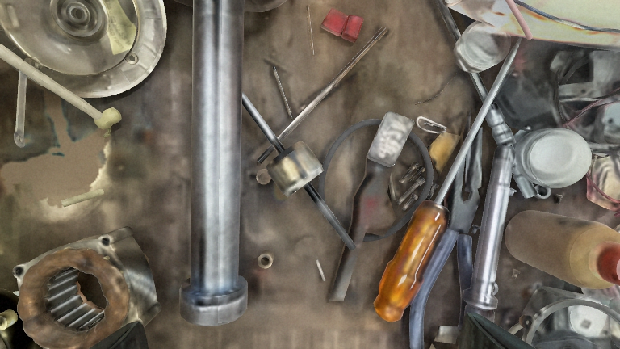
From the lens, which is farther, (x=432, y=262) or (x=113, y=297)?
(x=432, y=262)

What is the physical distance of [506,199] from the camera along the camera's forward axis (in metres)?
0.282

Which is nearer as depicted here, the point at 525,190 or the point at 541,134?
the point at 541,134

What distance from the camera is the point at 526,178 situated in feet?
0.957

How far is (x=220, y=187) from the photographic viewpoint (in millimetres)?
248

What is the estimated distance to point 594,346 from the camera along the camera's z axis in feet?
0.885

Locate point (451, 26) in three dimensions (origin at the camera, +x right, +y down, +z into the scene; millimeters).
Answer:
(116, -121, 289)

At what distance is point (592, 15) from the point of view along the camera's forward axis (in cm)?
21.2

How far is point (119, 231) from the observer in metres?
0.266

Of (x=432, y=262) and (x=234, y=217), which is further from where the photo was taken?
(x=432, y=262)

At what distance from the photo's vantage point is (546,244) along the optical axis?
0.246 m

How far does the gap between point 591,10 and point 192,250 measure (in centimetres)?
29.7

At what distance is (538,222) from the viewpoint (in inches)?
10.50

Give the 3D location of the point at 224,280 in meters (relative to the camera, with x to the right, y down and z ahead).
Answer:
(-0.062, 0.077, 0.255)

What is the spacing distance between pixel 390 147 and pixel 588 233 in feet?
0.450

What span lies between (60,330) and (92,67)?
19.4 centimetres

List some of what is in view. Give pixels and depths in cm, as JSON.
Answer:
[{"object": "thin rod", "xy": [375, 37], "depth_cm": 29.0}, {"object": "flanged steel cylinder", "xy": [211, 121], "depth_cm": 24.2}, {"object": "motor stator housing", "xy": [43, 296], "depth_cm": 24.9}, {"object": "small bottle", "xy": [564, 250], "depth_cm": 22.9}, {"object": "orange handled screwdriver", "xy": [429, 232], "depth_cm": 27.3}, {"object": "metal rotor", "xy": [289, 161], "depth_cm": 25.8}]

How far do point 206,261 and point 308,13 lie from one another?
0.690 feet
